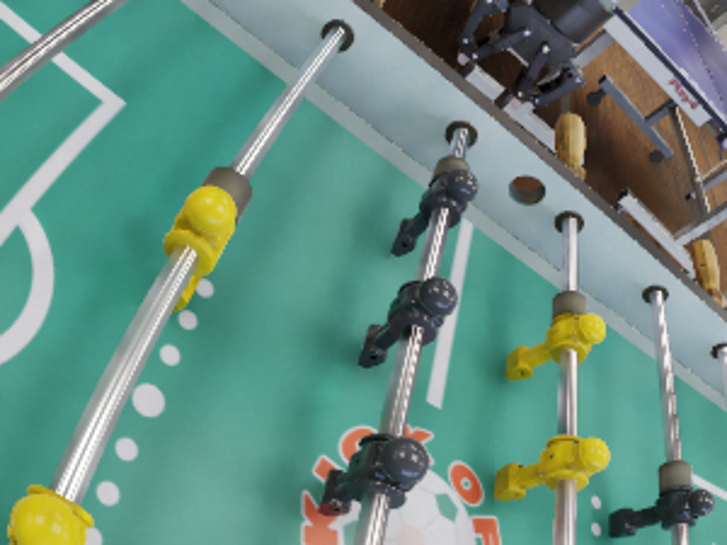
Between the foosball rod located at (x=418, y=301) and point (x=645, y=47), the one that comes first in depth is the foosball rod located at (x=418, y=301).
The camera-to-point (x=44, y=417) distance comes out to 317 millimeters.
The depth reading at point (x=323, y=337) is 459 millimeters.
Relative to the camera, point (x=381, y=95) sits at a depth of 560 millimeters.
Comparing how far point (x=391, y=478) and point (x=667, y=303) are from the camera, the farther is point (x=667, y=303).
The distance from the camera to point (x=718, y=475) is 676 millimeters.
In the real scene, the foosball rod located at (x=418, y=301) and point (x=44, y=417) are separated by 244 millimeters, point to point.
